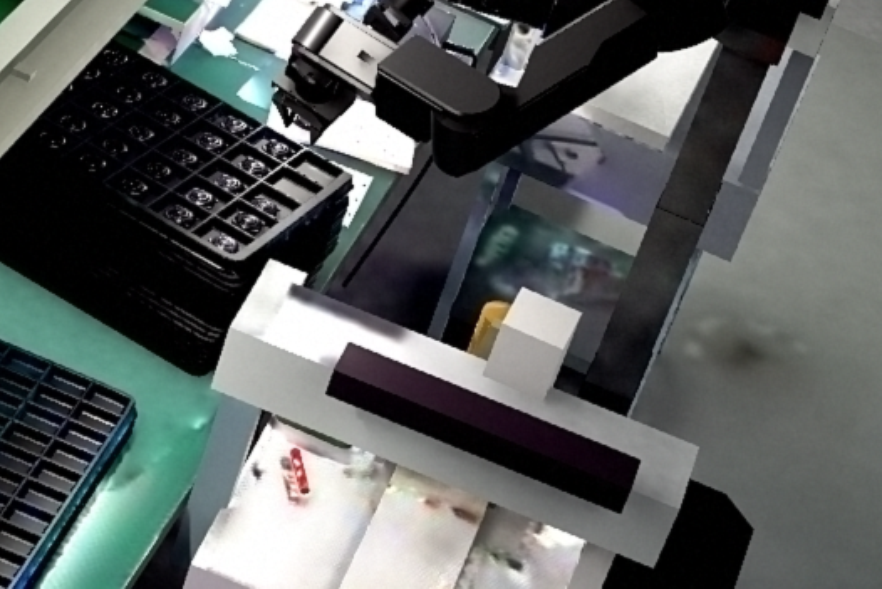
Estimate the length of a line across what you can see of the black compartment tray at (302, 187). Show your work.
True size ≈ 39.1 cm
Edge pixels: (68, 97), (300, 229)
Size in the image = sqrt((300 - 68)^2 + (229 - 97)^2) = 267 px
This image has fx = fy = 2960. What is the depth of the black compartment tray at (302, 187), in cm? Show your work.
Distance from the camera = focal length * true size / size in the image = 2960 * 39.1 / 267 = 433.5 cm
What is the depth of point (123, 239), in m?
4.01
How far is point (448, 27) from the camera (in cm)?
489.7
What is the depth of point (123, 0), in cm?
323.5
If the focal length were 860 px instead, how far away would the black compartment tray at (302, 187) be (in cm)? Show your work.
Distance from the camera = focal length * true size / size in the image = 860 * 39.1 / 267 = 125.9 cm
